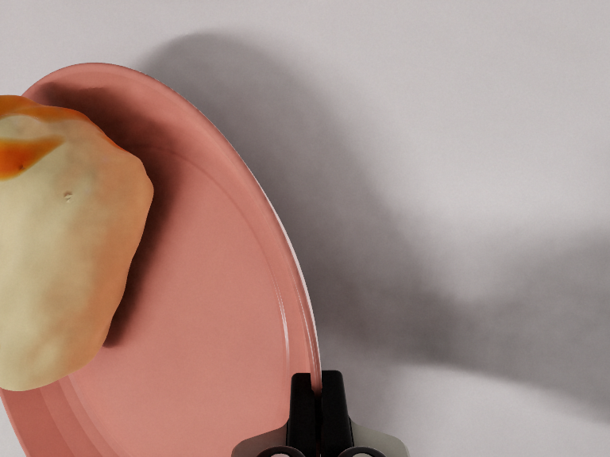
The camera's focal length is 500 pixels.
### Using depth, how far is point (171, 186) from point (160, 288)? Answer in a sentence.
From point (171, 186) to point (160, 288) it is 4.2 centimeters.

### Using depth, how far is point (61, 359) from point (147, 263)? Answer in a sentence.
From point (61, 359) to point (147, 263) it is 4.8 centimeters.

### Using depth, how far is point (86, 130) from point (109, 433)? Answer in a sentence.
From point (86, 130) to point (109, 433) it is 14.6 centimeters.

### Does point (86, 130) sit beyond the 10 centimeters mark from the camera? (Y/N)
Y.

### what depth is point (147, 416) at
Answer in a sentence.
From where the picture was taken, point (147, 416) is about 21.7 centimeters away.

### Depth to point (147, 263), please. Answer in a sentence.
Point (147, 263) appears at a camera distance of 20.3 centimeters.

